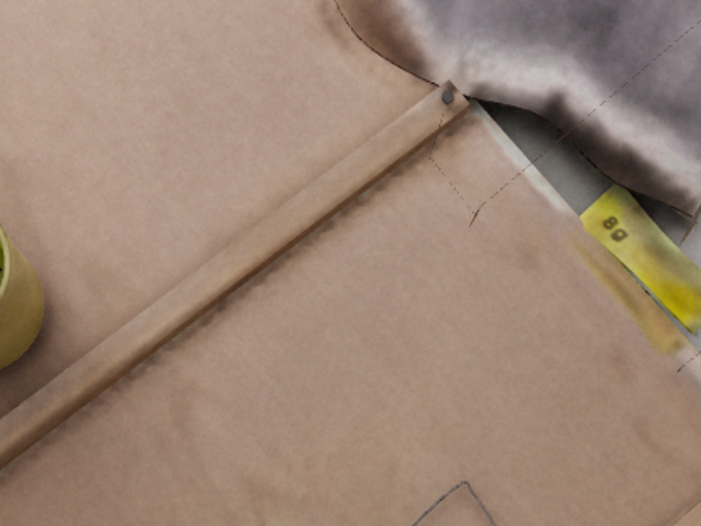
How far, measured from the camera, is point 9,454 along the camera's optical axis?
68.1 centimetres

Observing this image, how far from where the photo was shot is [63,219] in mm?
729

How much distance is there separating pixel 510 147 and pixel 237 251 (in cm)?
16.8

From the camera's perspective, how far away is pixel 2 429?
26.92 inches

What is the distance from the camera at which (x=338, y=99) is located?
753 millimetres

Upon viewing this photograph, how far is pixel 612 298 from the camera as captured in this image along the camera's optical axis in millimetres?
730

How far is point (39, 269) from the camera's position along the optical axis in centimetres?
72.1

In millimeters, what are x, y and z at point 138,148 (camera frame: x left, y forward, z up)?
(121, 741, 65)

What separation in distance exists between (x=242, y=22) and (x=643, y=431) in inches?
12.83

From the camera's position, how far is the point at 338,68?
758 mm

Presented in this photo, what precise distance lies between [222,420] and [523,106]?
0.784ft

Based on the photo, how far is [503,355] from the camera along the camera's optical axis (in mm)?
719

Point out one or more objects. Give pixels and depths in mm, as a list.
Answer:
- yellow rectangle (632, 224): 739 mm

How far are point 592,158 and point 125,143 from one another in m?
0.262

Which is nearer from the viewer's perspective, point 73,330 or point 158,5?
point 73,330

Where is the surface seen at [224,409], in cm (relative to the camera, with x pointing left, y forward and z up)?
(6.9, 70.5, -8.0)
